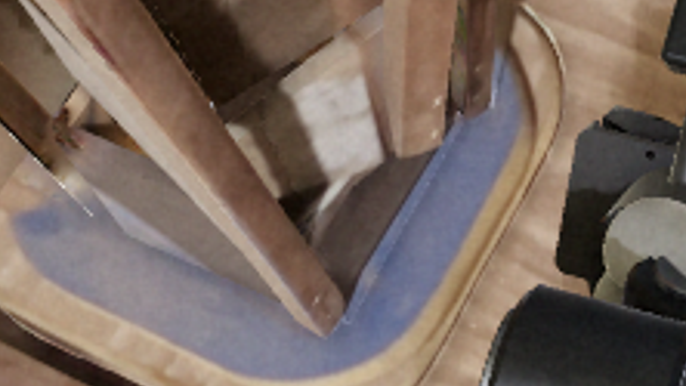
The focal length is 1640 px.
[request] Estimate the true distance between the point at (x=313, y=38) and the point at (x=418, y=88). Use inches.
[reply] 2.2 inches
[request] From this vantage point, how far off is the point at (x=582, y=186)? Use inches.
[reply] 26.1 inches
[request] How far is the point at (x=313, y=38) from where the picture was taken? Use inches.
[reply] 30.8 inches
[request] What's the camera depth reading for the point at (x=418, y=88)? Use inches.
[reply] 31.0 inches
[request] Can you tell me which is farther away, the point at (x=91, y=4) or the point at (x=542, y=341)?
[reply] the point at (x=91, y=4)
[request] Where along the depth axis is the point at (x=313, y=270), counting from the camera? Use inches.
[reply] 35.0 inches
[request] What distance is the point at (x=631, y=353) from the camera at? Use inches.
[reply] 19.3 inches
